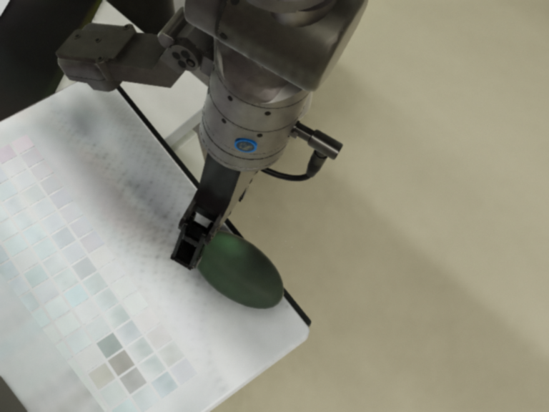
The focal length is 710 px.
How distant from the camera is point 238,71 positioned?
37.3cm

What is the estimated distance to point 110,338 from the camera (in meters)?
0.60

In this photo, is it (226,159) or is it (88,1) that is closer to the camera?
(226,159)

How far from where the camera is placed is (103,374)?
0.58 m

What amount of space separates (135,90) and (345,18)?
585 millimetres

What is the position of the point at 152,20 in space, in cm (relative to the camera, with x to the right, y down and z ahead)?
(-22.0, -33.5, 128.8)

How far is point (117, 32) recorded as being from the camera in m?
0.46

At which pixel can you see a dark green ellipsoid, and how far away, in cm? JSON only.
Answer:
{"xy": [253, 277], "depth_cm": 59.9}

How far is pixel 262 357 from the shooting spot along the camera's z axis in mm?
595

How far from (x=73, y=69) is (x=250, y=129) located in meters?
0.14

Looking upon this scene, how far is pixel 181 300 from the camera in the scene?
2.018 ft

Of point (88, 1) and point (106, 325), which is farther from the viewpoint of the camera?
point (88, 1)

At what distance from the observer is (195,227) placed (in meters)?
0.52

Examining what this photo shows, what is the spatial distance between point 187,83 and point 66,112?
0.21m

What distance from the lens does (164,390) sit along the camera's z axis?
57.8 centimetres

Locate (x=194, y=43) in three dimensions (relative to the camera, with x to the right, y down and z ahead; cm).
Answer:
(-4.4, -9.1, 39.7)

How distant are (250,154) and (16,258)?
11.85 inches

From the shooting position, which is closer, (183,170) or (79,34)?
(79,34)
